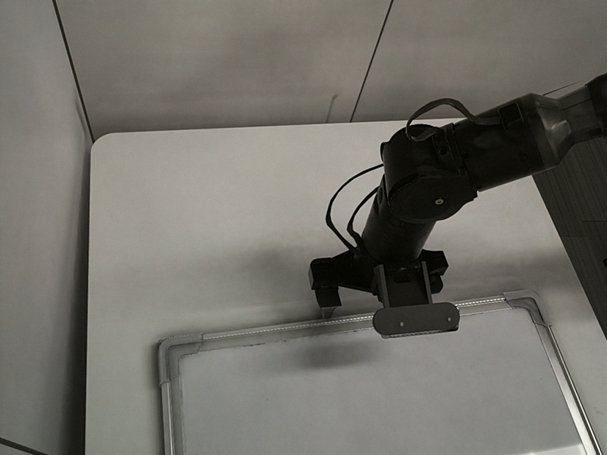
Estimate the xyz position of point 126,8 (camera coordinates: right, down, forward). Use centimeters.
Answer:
(-19.0, -23.5, 55.9)

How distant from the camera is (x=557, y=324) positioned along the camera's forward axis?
63.4cm

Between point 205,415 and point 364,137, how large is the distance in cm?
42.3

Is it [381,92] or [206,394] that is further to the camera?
[381,92]

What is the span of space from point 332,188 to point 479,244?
0.666ft

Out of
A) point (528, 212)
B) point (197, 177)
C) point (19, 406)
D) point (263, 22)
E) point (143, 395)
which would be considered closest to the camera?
point (19, 406)

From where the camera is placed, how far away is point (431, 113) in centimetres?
81.0

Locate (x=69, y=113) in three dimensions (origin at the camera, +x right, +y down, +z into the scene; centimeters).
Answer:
(-26.9, -13.2, 60.2)

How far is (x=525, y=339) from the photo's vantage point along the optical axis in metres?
0.602

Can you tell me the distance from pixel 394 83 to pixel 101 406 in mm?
549

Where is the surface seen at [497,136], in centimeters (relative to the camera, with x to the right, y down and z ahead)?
(13.6, -6.4, 36.6)

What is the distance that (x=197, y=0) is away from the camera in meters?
0.566

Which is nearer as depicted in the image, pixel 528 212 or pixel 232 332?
pixel 232 332

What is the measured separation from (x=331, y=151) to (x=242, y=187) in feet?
0.447

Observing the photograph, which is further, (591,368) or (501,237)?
(501,237)

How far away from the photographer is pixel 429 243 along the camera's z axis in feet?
2.181

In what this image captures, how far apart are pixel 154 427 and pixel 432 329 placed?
286mm

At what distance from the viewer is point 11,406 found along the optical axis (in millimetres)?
403

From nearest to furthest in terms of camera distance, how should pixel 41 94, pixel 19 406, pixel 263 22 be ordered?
pixel 19 406 < pixel 41 94 < pixel 263 22

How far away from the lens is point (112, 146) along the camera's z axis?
66.7cm

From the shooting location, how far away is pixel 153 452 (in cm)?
50.3

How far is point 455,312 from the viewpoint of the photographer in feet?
1.538

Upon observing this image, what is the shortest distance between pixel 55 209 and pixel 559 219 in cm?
155.6
